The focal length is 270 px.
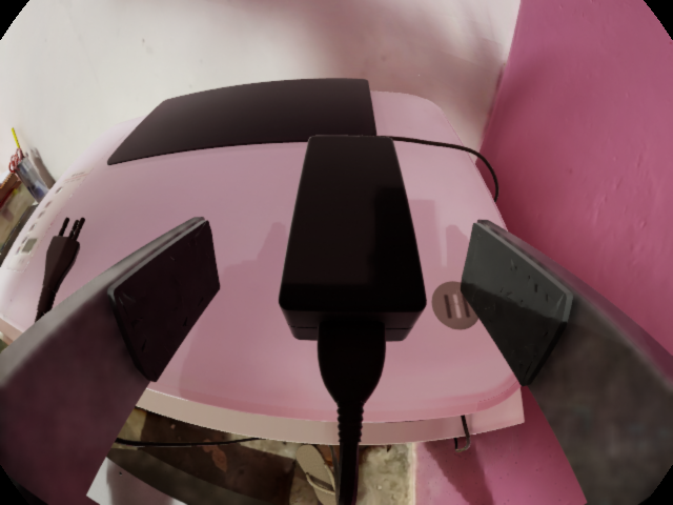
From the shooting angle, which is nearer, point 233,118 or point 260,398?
point 260,398

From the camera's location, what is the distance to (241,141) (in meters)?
0.186

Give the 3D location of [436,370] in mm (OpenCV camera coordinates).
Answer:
(37, 44, 90)

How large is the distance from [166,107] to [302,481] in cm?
100.8

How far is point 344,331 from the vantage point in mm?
78

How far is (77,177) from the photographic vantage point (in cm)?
18.6

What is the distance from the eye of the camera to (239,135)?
192 millimetres

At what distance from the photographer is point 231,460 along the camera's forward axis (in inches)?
27.44

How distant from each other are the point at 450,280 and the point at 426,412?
0.058 meters

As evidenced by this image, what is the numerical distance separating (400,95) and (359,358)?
0.264 metres

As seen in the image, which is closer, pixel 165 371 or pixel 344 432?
pixel 344 432

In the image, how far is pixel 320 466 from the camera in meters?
0.690

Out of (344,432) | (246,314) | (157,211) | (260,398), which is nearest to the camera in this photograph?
(344,432)

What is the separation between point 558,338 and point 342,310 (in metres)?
0.055

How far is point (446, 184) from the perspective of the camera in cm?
15.4

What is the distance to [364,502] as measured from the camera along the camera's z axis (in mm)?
619

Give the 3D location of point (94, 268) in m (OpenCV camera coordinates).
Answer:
(-0.145, 0.010, 0.119)
